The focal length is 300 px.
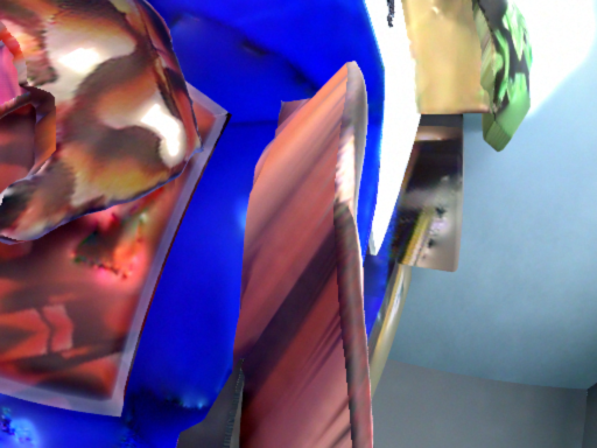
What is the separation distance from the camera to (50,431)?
187 millimetres

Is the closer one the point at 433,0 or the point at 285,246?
the point at 285,246

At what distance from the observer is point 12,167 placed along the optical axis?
17.9 centimetres

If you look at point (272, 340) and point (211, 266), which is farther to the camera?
point (211, 266)

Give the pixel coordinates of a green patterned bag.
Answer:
(506, 22)

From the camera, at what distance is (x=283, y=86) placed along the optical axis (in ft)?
1.122

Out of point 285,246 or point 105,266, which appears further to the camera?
point 105,266

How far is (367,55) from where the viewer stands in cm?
26.3

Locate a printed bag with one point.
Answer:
[297, 187]

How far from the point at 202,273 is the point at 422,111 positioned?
2.577 ft

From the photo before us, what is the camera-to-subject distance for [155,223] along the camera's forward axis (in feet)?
0.983

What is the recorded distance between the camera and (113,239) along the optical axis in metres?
0.265

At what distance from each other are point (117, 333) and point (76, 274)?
77 mm

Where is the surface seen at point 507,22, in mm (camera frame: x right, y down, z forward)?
(535, -514, 501)

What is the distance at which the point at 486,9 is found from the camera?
1.609ft

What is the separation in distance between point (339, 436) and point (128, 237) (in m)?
0.294

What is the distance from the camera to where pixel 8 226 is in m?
0.145

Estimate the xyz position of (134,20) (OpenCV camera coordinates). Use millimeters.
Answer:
(-166, -206, 219)
